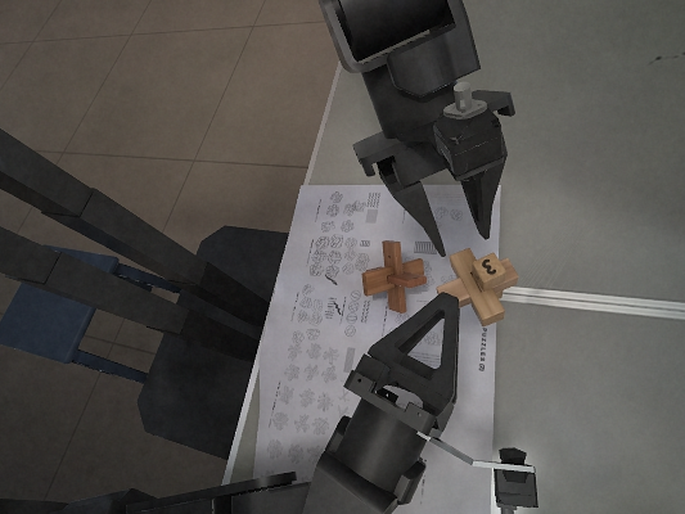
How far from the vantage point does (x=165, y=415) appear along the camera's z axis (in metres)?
1.071

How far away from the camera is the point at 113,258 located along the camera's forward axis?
1.063 metres

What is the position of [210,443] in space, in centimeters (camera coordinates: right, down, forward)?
(-32.4, 45.8, 100.8)

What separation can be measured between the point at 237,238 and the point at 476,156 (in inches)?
43.66

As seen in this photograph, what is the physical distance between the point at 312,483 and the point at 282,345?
0.279 meters

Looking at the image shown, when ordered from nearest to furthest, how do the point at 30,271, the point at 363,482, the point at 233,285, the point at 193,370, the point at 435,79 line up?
the point at 435,79 < the point at 363,482 < the point at 30,271 < the point at 233,285 < the point at 193,370

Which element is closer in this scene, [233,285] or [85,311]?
[233,285]

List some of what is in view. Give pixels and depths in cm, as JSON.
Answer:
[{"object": "brown wooden cross burr puzzle", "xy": [402, 278], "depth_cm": 47.2}, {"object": "stool", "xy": [49, 328], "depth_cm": 102.7}, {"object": "light wooden burr stick", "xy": [487, 265], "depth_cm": 30.6}]

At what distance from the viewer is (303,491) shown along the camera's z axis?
28.3cm

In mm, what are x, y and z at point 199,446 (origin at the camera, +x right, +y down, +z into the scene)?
(-350, 466, 1013)

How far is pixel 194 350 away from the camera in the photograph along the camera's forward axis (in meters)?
1.124

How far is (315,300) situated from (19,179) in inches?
14.61

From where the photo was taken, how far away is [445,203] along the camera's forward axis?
56.1 centimetres

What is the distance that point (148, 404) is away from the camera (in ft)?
3.602

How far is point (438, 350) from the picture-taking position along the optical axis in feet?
1.598

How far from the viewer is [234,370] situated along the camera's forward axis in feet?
3.500

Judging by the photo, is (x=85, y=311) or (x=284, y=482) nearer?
(x=284, y=482)

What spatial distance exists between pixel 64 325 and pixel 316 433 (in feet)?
2.753
